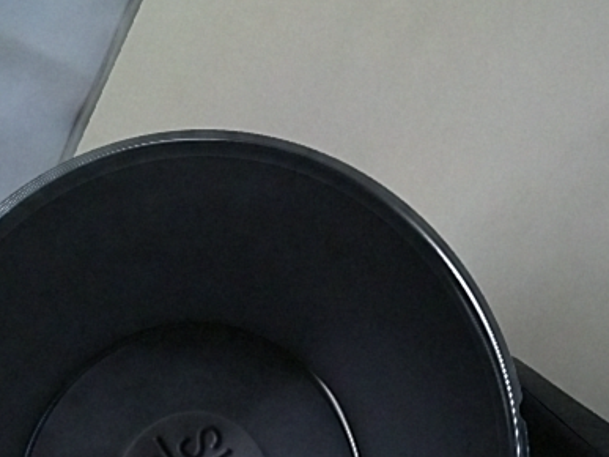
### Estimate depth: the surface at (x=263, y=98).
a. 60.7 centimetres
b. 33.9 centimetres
b. 33.9 centimetres

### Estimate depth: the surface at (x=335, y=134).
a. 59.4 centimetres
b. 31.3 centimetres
b. 31.3 centimetres

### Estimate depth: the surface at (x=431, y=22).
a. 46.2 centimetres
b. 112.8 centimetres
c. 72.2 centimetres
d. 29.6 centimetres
d. 29.6 centimetres

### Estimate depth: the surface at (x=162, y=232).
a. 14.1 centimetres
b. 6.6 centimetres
a. 14.1 centimetres

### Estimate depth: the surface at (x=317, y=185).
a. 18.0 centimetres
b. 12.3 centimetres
b. 12.3 centimetres

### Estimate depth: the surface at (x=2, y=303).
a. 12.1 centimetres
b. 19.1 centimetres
a. 12.1 centimetres

